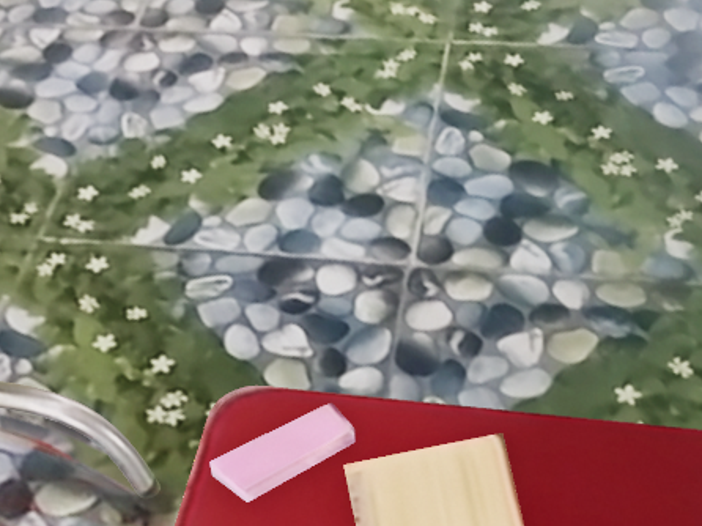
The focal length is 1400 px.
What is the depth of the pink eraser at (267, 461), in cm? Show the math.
Real size ≈ 5.9 cm
Endpoints: (223, 484), (347, 422)
Apparent size = √((347 − 223)² + (484 − 422)²) = 139 px
Depth = focal length × real size / apparent size = 1400 × 5.9 / 139 = 59.4 cm
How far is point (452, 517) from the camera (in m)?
0.56
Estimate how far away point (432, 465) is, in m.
0.58
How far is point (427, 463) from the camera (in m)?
0.58
